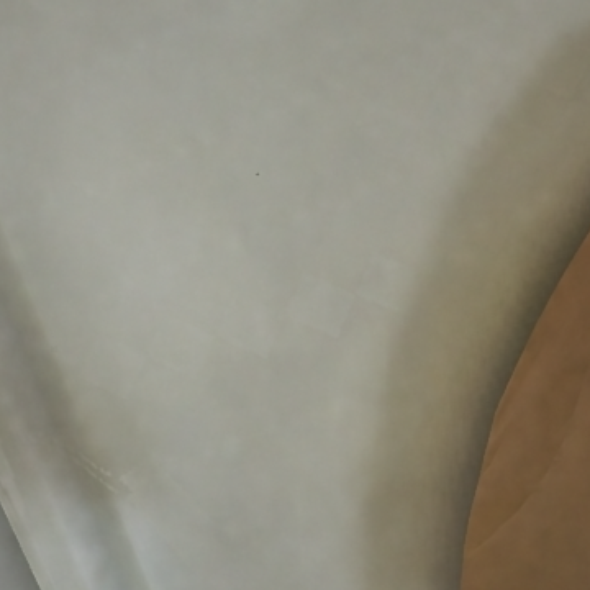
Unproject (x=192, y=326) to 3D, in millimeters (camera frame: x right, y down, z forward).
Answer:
(-18, 6, 117)

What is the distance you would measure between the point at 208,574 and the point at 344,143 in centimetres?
8.4

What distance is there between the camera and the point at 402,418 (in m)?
0.120

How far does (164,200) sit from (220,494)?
0.178 ft

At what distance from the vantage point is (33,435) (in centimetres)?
12.1

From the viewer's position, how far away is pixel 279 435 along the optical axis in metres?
0.121

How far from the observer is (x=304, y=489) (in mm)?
123

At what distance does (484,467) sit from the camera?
0.340 feet

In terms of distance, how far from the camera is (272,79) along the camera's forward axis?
109mm

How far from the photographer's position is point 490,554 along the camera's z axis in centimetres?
10.6

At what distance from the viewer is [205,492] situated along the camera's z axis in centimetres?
12.2

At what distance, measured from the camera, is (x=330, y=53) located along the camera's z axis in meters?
0.109

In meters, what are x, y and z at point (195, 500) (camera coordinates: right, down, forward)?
(-0.019, 0.039, 0.123)

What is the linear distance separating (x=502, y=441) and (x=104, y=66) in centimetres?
8.6

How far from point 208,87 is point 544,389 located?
2.79 inches

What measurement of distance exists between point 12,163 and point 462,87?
74mm

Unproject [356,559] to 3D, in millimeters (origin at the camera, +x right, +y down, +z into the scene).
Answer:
(12, 52, 126)
